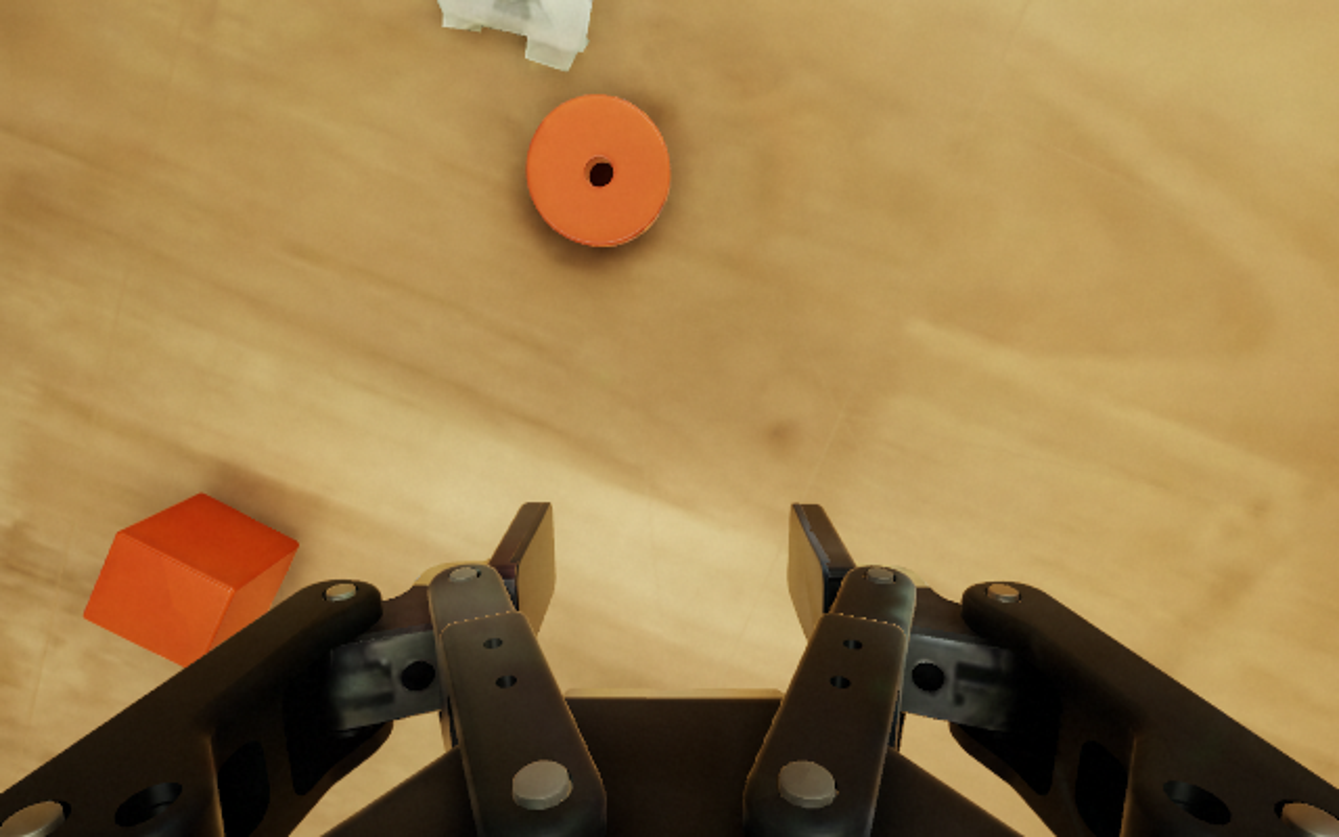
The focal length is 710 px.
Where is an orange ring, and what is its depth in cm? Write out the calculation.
Location: (611, 122)
Edge pixels: (533, 137), (665, 203)
Size in the image = √((665 − 533)² + (203 − 137)²) = 148 px
True size ≈ 3.7 cm
Distance from the camera = focal length × true size ÷ size in the image = 710 × 3.7 ÷ 148 = 17.8 cm
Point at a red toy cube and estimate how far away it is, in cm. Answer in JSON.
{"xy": [229, 555], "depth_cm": 19.3}
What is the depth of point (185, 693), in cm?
8.8
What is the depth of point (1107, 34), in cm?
18.2
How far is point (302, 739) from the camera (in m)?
0.114
